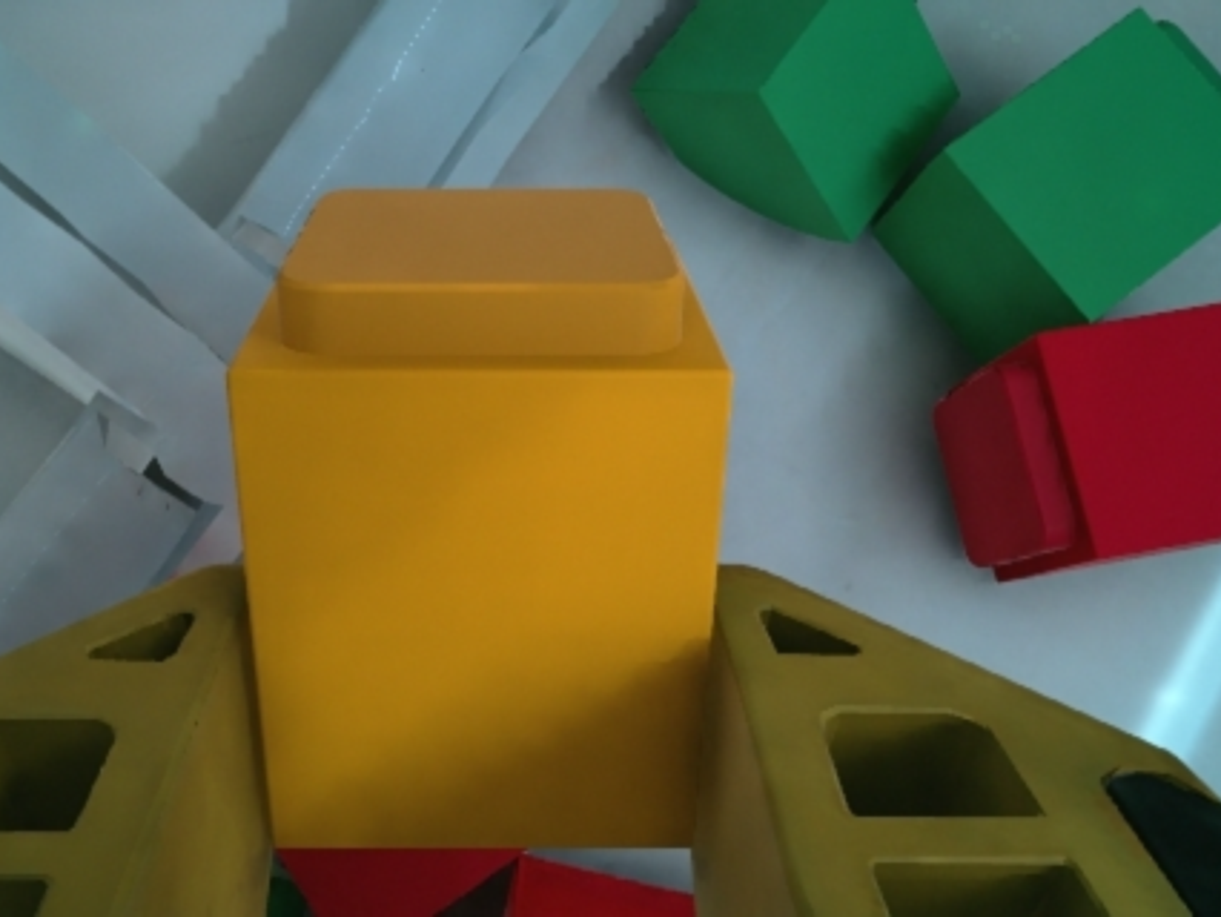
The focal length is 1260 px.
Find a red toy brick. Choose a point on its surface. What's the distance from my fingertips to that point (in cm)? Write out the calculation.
Where the fingertips would meet: at (484, 587), depth ≈ 10.4 cm
Red toy brick: at (1156, 448), depth ≈ 17.0 cm
Forward = object depth − fingertip depth = 17.0 − 10.4 = 6.6 cm
Right of the fingertips ≈ 9.0 cm
Down from the fingertips ≈ -1.2 cm
Total distance = √(forward² + right² + down²) = √(6.6² + 9.0² + (-1.2)²) = 11.2 cm
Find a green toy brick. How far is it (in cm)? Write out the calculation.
Position in the image: (1053, 161)
Edge pixels: (1007, 103), (1146, 283)
Span in pixels = √((1146 − 1007)² + (283 − 103)²) = 227 px
Physical span ≈ 3.2 cm
Depth = focal length × physical span ÷ span in pixels = 1260 × 3.2 ÷ 227 = 17.8 cm
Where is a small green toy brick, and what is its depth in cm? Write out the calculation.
Position in the image: (821, 147)
Edge pixels: (693, 7), (910, 166)
Span in pixels = √((910 − 693)² + (166 − 7)²) = 269 px
Physical span ≈ 4.3 cm
Depth = focal length × physical span ÷ span in pixels = 1260 × 4.3 ÷ 269 = 20.1 cm
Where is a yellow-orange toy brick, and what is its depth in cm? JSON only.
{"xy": [505, 640], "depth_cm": 8.7}
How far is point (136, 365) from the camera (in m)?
0.147
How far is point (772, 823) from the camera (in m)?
0.069
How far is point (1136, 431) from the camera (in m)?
0.171
